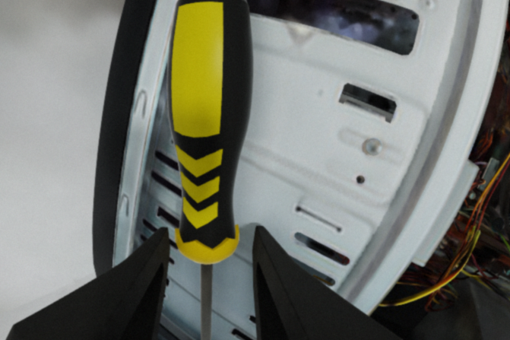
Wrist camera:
Up/down to aim the fingers at point 378,36 (camera frame)	up
shift to point the gripper at point 120,246 (cm; count left and up as positive)	[6, -4]
gripper lateral delta to point 378,36 (cm; count left as positive)	-11
approach-axis distance from the fingertips to point 378,36 (cm)	9
